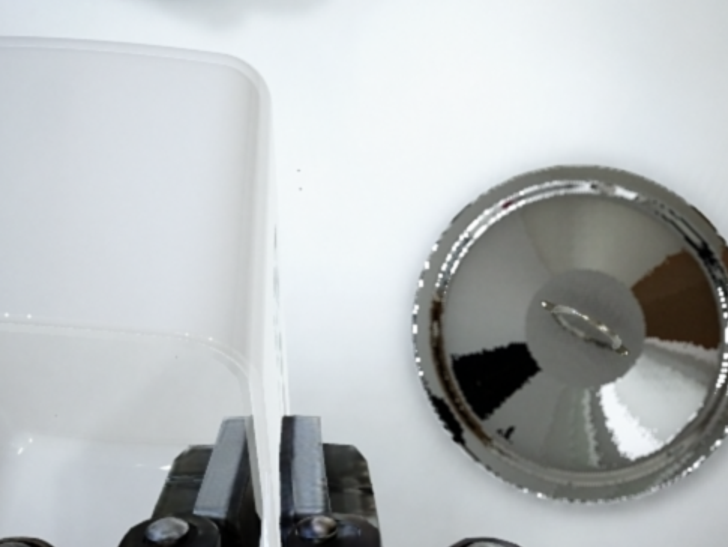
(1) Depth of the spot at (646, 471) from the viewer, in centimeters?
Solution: Around 26.3 centimeters.
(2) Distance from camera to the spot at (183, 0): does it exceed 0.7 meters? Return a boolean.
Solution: False
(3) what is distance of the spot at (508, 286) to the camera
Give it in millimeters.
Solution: Around 272 millimeters.
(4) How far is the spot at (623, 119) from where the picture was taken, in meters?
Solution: About 0.285 meters from the camera.
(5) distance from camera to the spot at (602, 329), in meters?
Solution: Depth: 0.257 meters.
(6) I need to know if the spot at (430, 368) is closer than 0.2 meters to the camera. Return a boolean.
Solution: False
